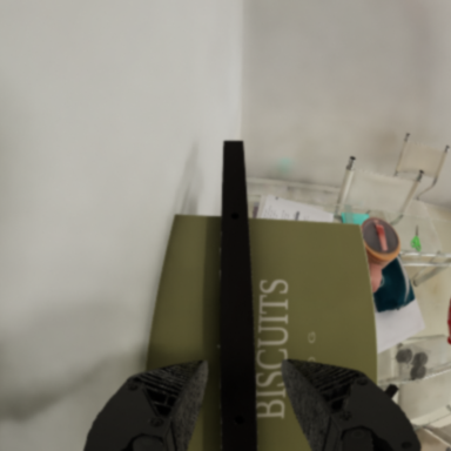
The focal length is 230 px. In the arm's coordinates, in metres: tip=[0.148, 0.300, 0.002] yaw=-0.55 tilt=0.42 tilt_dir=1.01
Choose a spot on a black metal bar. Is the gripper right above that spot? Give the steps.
Black metal bar: at (243, 375)
Where the gripper would land: (243, 364)
Gap right in the image ~ 0.000 m
Gap up in the image ~ -0.008 m
Image right, in the arm's axes = (cos(yaw), sin(yaw)) = (cos(-0.55), sin(-0.55)) = (0.853, -0.523)
Image up, in the arm's axes = (-sin(yaw), cos(yaw)) = (0.523, 0.853)
Move = gap right * image right + gap up * image up = 0.000 * (0.853, -0.523) + (-0.008) * (0.523, 0.853) = (-0.004, -0.007) m
New position = tip + move = (0.148, 0.300) + (-0.004, -0.007) = (0.144, 0.293) m
Length of the move = sqrt((-0.004)**2 + (-0.007)**2) = 0.008 m
Lined up (within 0.02 m)? 0.008 < 0.02, so yes
